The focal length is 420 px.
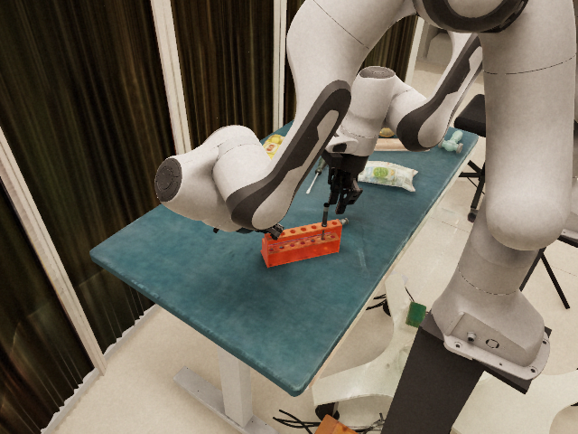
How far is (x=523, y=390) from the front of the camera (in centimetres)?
75.1

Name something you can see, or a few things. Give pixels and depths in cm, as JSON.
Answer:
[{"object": "white snack bag", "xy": [402, 174], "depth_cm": 124.0}, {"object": "orange rack", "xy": [319, 245], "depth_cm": 103.6}]

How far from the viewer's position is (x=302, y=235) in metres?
0.98

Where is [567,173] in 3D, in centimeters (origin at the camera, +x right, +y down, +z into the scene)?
(37.8, -5.9, 57.3)

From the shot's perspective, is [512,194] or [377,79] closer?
[512,194]

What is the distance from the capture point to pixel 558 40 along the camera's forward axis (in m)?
0.51

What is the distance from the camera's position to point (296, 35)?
1.817 feet

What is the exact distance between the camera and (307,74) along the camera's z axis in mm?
550

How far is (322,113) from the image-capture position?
554mm

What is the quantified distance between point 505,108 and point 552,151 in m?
0.08

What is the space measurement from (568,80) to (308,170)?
13.94 inches

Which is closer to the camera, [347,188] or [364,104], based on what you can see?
[364,104]

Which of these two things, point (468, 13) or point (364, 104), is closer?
point (468, 13)

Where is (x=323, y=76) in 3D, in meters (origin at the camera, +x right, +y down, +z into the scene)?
(0.045, -0.181, 0.543)

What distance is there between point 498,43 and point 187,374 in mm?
1399

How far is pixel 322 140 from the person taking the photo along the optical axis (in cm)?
58.8

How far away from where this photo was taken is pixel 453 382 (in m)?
0.88

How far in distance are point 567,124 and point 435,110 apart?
0.28 metres
